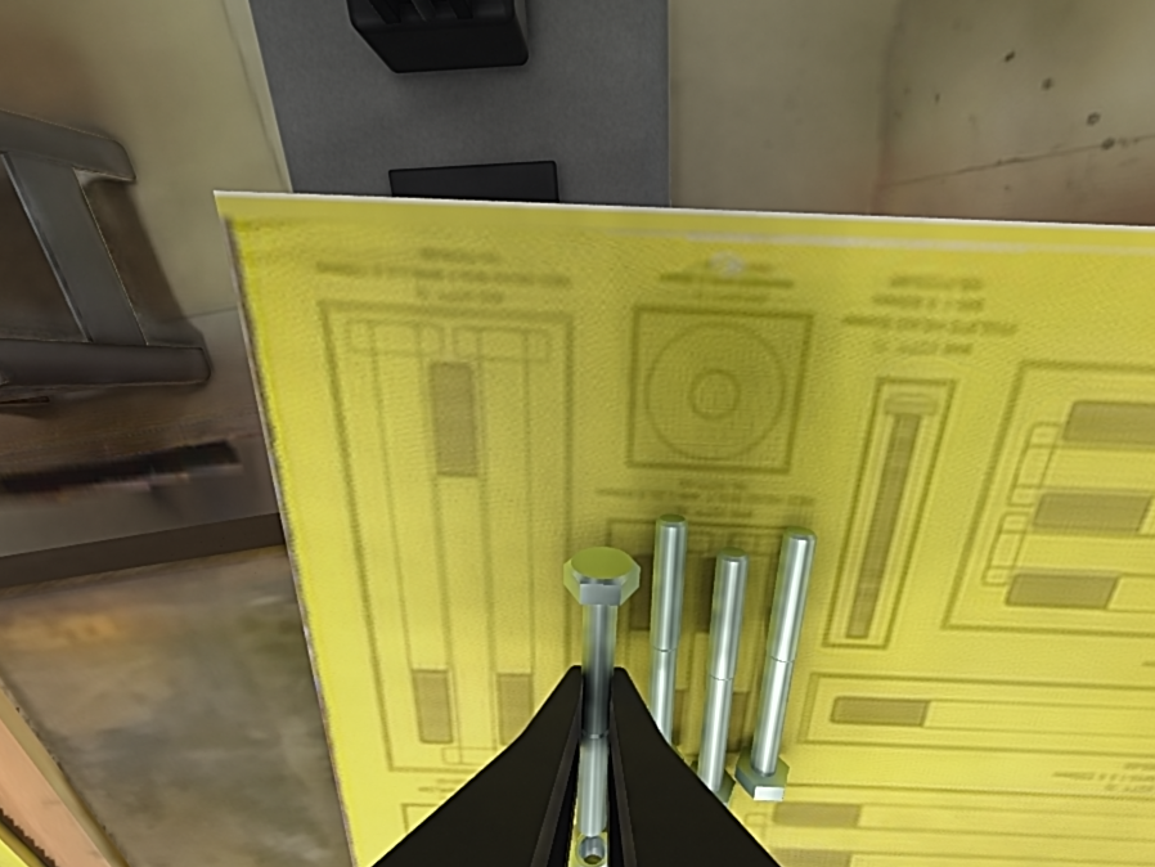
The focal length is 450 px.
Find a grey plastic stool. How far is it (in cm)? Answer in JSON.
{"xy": [118, 349], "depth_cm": 68.1}
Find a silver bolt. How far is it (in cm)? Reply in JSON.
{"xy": [713, 749], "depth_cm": 12.1}
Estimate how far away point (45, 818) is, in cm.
15.2
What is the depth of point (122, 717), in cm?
14.4
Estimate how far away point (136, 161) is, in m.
0.72
